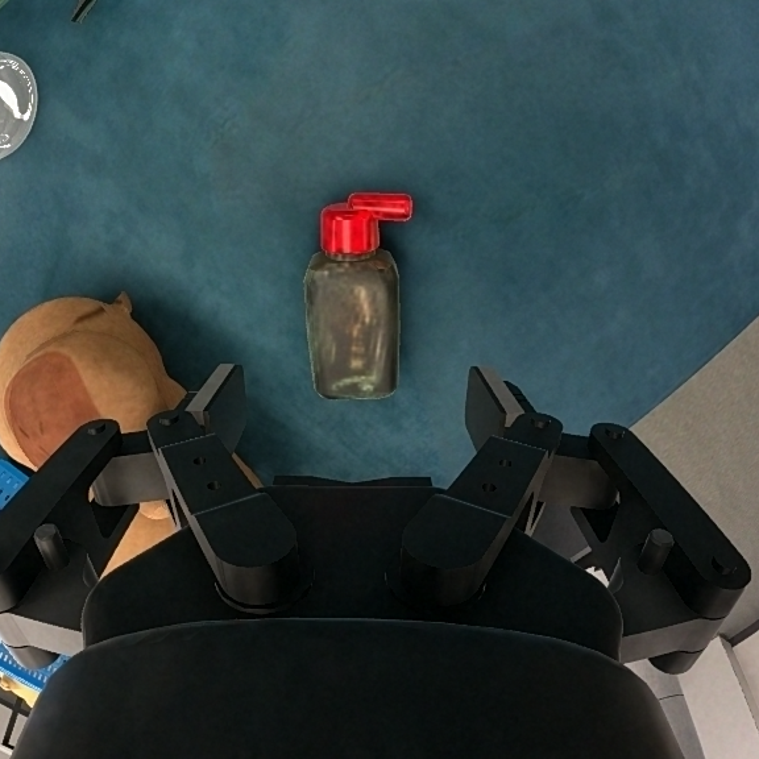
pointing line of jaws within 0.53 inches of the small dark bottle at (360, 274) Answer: No.
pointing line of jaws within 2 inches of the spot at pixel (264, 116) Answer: No.
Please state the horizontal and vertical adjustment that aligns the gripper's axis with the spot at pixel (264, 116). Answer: 1.8 inches to the left and 4.1 inches up.
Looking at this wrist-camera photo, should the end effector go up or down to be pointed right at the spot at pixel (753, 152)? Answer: Up.
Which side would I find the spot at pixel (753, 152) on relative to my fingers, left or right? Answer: Right.
